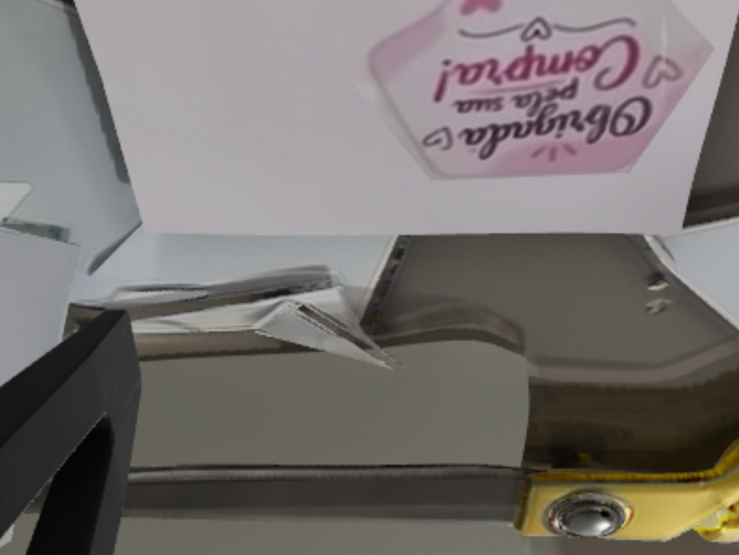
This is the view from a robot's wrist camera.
What's the length of the vector from the spot at pixel column 371, row 32 to the spot at pixel column 183, row 236? Answer in mm. Answer in JSON.
Answer:
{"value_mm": 61}
In this picture, how far from the camera is the spot at pixel column 183, row 236? Answer in mm. Answer in JSON.
Answer:
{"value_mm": 203}
How far from the camera would you say the spot at pixel column 623, row 0 is? Answer in mm. Answer in JSON.
Answer:
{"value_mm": 155}
Tell me the distance between the spot at pixel column 457, row 330 and the spot at pixel column 625, row 350. Answer in mm. Answer in JSON.
Answer:
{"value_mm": 33}
What's the depth of the spot at pixel column 527, row 516 in this frame? Answer in mm. Answer in JSON.
Answer:
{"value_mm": 244}
